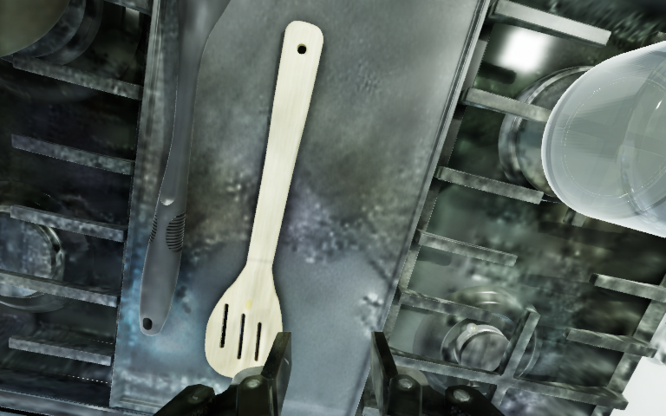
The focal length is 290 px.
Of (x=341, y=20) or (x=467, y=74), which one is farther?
(x=467, y=74)

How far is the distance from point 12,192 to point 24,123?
0.07m

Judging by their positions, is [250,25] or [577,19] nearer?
[250,25]

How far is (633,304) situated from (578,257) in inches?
2.52

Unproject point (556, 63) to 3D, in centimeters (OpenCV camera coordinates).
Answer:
(20.3, -13.1, 26.2)

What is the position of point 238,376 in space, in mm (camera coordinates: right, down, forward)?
(-40, 71, 121)

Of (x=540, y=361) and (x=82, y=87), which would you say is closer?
(x=82, y=87)

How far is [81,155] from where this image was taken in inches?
8.63

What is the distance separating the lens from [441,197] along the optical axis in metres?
0.29

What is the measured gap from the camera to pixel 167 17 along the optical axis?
8.09 inches

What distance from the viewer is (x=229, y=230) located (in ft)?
0.79

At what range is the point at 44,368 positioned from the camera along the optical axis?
286 millimetres

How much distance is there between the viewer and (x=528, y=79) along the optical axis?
10.40 inches

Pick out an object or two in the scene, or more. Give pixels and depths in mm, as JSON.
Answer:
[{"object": "dark grey utensil", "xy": [163, 275], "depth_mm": 224}, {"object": "wooden spatula", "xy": [251, 288], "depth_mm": 244}, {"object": "black stovetop", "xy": [35, 282], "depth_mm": 241}]

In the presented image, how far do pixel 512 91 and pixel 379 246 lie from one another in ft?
0.62

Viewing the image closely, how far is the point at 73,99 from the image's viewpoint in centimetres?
25.8

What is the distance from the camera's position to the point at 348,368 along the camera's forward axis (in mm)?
273

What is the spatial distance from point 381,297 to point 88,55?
0.33 metres
